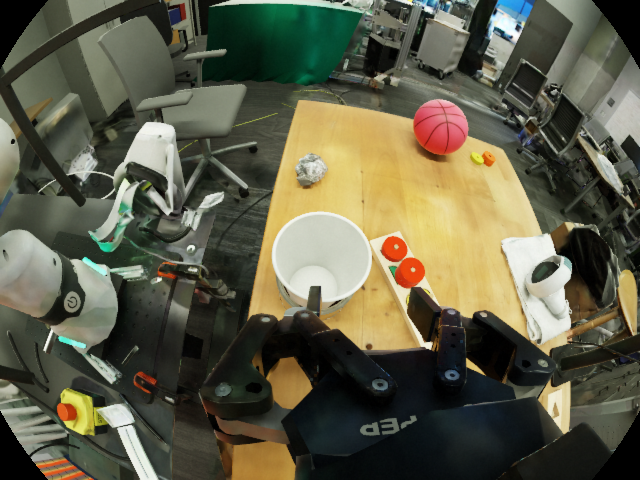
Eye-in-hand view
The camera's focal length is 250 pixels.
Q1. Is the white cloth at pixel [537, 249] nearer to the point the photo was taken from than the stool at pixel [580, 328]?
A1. Yep.

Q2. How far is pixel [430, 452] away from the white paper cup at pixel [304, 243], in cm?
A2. About 25.0 centimetres.

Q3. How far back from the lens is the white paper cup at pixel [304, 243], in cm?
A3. About 27.4 centimetres.

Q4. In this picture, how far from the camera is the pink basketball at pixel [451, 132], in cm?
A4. About 39.5 centimetres.

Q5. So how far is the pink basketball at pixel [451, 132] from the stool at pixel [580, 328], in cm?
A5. About 122.7 centimetres.

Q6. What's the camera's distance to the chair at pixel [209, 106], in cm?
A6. About 105.4 centimetres.

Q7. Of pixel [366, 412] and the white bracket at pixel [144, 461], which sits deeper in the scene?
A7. The white bracket at pixel [144, 461].

